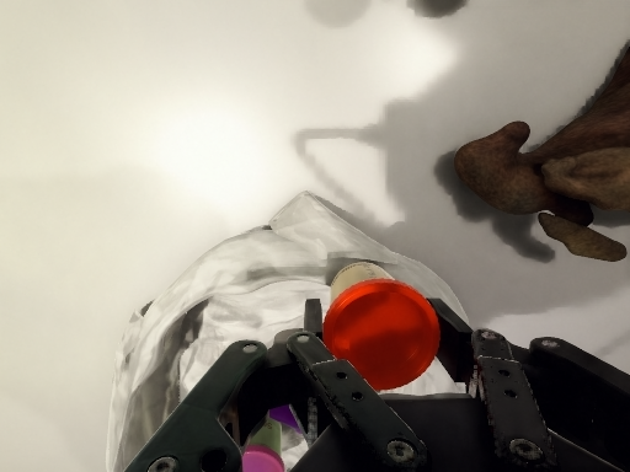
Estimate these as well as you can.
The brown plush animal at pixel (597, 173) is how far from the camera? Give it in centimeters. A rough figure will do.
20cm

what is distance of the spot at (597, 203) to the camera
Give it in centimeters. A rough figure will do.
20cm

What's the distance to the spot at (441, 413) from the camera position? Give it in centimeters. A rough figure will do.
9cm

